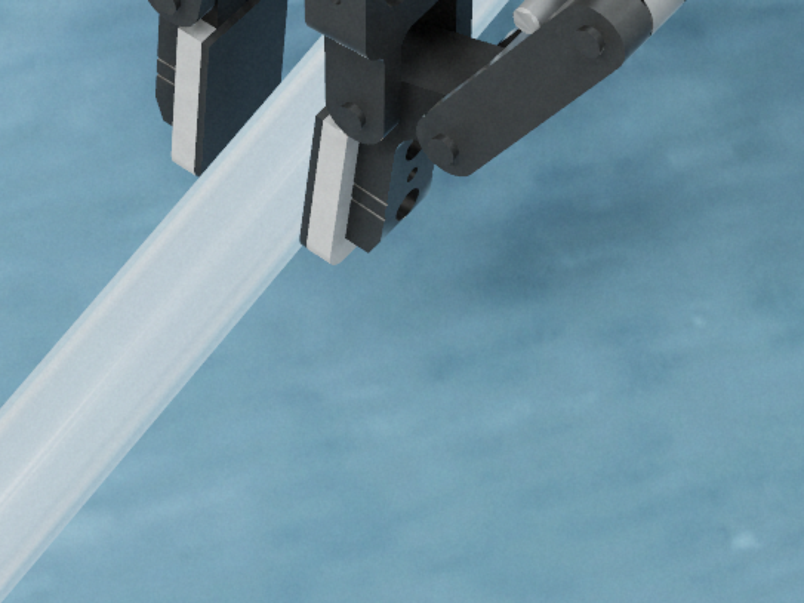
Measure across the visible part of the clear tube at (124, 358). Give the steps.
True span ≈ 2.1 cm
Edges: (77, 318), (172, 399)
Apparent span = √((172 − 77)² + (399 − 318)²) = 125 px
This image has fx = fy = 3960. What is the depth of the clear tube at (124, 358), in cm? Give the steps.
Depth = focal length × true span ÷ apparent span = 3960 × 2.1 ÷ 125 = 66.5 cm
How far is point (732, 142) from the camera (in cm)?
73.0
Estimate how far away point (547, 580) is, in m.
0.693
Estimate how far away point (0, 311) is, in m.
0.724
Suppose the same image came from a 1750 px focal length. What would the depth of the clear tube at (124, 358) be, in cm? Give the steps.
Depth = focal length × true span ÷ apparent span = 1750 × 2.1 ÷ 125 = 29.4 cm
